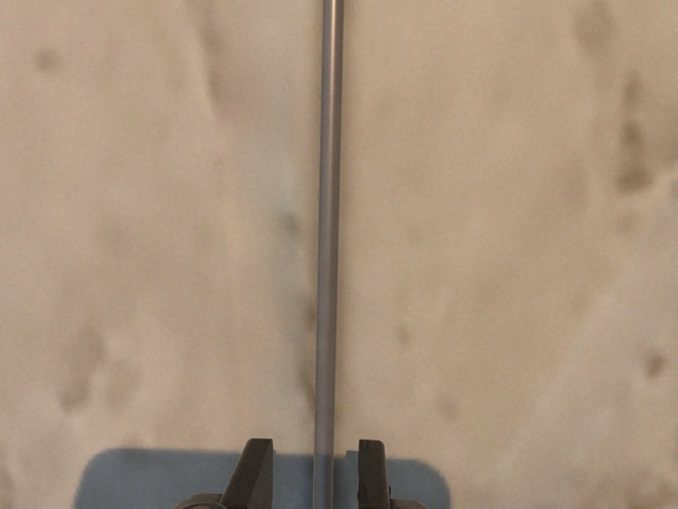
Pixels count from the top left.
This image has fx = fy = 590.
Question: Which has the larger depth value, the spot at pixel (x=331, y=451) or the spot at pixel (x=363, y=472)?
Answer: the spot at pixel (x=331, y=451)

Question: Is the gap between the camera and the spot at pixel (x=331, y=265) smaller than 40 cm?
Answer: yes

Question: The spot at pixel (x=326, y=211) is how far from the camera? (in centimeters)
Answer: 17.9 cm

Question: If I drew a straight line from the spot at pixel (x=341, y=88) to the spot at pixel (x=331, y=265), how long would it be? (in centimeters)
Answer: 5.3 cm

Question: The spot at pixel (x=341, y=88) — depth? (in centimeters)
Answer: 17.7 cm

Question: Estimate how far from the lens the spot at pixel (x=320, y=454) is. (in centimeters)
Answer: 18.8 cm

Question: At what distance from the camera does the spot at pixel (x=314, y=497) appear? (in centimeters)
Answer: 19.1 cm

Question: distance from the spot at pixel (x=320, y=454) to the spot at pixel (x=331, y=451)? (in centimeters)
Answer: 0.4 cm

